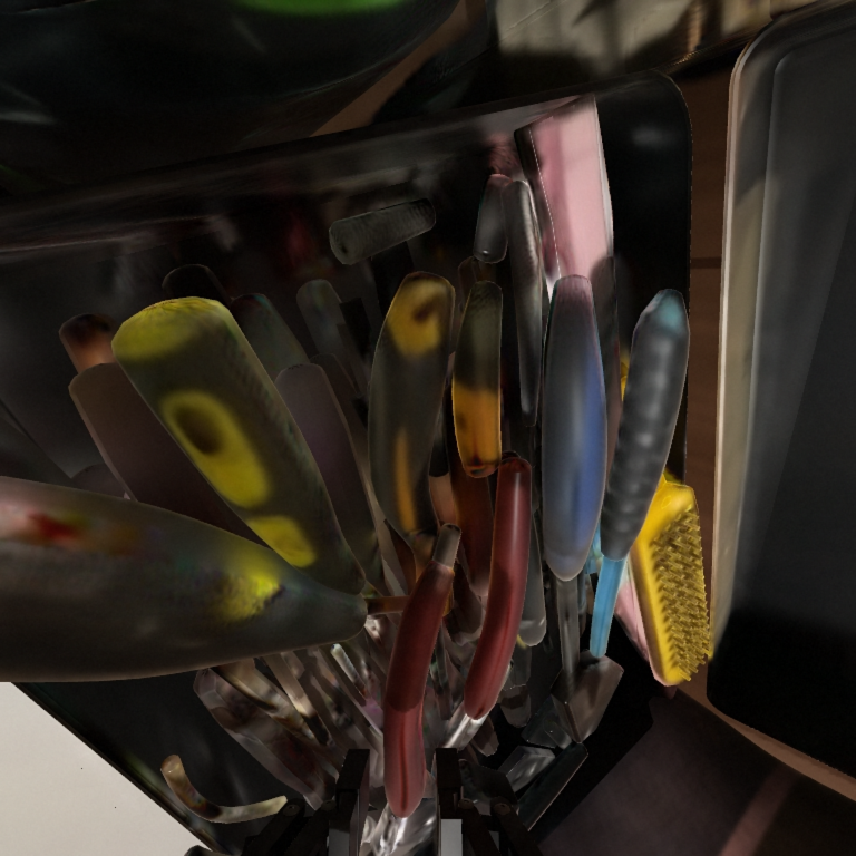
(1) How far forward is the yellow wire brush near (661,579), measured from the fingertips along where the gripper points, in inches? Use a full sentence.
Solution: Looking down the gripper's axis, the fingertips are behind the yellow wire brush near (661,579) by 2.9 in.
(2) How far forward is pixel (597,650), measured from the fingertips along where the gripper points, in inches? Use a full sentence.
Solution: Looking down the gripper's axis, the fingertips are behind pixel (597,650) by 2.4 in.
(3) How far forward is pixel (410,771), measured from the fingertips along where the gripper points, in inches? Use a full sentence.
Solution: Looking down the gripper's axis, the fingertips are behind pixel (410,771) by 0.3 in.
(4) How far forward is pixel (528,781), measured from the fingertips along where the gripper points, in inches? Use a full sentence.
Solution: Looking down the gripper's axis, the fingertips are behind pixel (528,781) by 5.4 in.
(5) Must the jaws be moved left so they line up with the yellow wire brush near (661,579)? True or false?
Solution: False.
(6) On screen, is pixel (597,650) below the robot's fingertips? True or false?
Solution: False.
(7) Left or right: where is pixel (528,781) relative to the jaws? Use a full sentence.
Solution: For alignment with pixel (528,781), the direction of travel is right.
